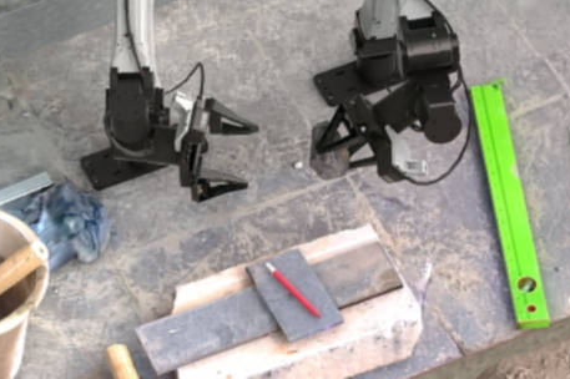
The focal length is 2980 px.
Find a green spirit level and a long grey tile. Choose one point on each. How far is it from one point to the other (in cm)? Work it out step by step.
Green spirit level: at (518, 236), depth ≈ 456.7 cm
Long grey tile: at (191, 339), depth ≈ 437.6 cm
Offset in the image plane ≈ 52.5 cm
Depth offset = 456.7 − 437.6 = 19.1 cm
Straight-line distance = √(offset in the image plane² + depth offset²) = √(52.5² + 19.1²) = 55.9 cm
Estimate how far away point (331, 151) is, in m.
4.38
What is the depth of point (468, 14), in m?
4.93
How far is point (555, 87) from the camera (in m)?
4.80
